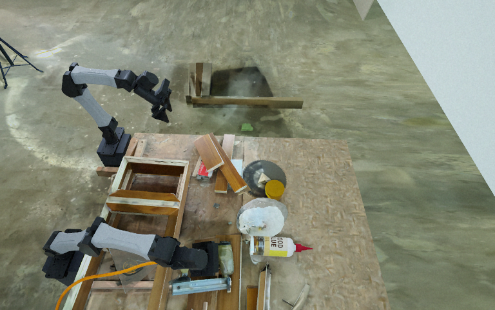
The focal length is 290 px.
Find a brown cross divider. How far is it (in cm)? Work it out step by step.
Position in the image: (116, 201)
Edges: (106, 200), (179, 206)
Span in the image = √((179 − 106)² + (206 − 200)²) = 73 px
True span ≈ 30.0 cm
Depth = focal length × true span ÷ span in the image = 290 × 30.0 ÷ 73 = 119.2 cm
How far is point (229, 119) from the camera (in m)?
2.838
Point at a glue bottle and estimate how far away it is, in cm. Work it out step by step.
Position in the image: (281, 245)
Edges: (250, 245), (295, 247)
Span in the image = √((295 − 250)² + (247 − 245)²) = 45 px
True span ≈ 19.0 cm
Depth = focal length × true span ÷ span in the image = 290 × 19.0 ÷ 45 = 122.4 cm
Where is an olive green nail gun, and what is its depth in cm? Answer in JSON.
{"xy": [223, 262], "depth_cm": 109.5}
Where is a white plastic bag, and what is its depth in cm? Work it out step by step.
Position in the image: (274, 221)
Edges: (239, 221), (283, 221)
Span in the image = 283 − 239 = 44 px
True span ≈ 18.2 cm
Depth = focal length × true span ÷ span in the image = 290 × 18.2 ÷ 44 = 120.0 cm
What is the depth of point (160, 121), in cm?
278.1
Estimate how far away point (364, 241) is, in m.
1.254
